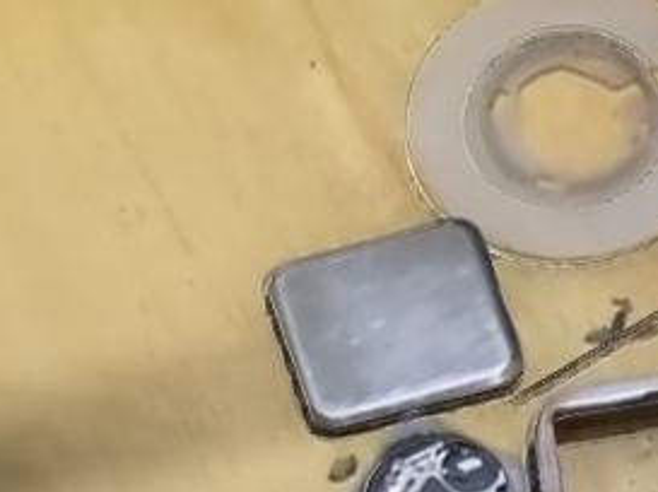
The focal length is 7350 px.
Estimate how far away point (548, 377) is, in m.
1.112
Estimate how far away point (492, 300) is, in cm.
111.6
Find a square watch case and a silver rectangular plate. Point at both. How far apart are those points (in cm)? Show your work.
Square watch case: at (615, 413), depth ~ 110.2 cm
Silver rectangular plate: at (341, 336), depth ~ 111.5 cm
Difference across the image ~ 4.3 cm
Depth difference = 111.5 - 110.2 = 1.3 cm
Total distance = sqrt(difference across the image**2 + depth difference**2) = sqrt(4.3**2 + 1.3**2) = 4.5 cm
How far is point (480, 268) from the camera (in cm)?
111.9
